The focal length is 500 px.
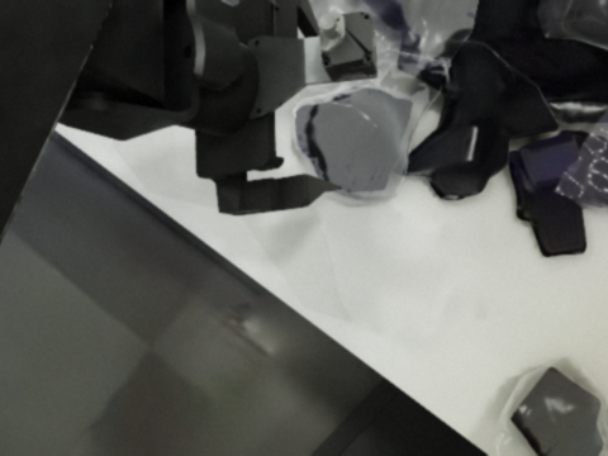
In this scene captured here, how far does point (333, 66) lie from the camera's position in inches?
9.59

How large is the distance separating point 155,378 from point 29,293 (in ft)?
1.236

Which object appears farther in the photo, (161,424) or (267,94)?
(161,424)

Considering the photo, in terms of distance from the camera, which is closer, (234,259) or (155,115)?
(155,115)

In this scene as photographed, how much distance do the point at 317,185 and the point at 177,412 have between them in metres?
1.040

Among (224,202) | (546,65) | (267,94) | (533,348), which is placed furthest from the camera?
(533,348)

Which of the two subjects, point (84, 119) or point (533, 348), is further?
point (533, 348)

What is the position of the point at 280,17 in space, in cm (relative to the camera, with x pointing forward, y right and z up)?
(30.6, -1.4, 12.9)

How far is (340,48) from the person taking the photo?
0.241 meters

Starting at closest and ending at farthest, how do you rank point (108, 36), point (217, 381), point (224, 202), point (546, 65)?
1. point (108, 36)
2. point (224, 202)
3. point (546, 65)
4. point (217, 381)

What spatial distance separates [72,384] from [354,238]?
1.062m

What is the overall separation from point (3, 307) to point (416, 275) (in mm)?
1194

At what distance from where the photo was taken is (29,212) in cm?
128.8

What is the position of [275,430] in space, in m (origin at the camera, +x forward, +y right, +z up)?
(1.175, -0.065, -0.473)

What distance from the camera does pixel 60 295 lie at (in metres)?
1.262

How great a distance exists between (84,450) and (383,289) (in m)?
1.093

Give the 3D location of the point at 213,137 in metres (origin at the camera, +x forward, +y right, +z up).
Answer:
(0.317, -0.056, 0.057)

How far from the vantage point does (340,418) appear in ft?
3.802

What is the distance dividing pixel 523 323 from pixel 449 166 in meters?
0.152

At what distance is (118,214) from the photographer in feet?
4.136

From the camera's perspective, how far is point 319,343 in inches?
46.36

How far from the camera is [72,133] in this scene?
19.04 inches

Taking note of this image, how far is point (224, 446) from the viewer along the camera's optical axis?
1186mm
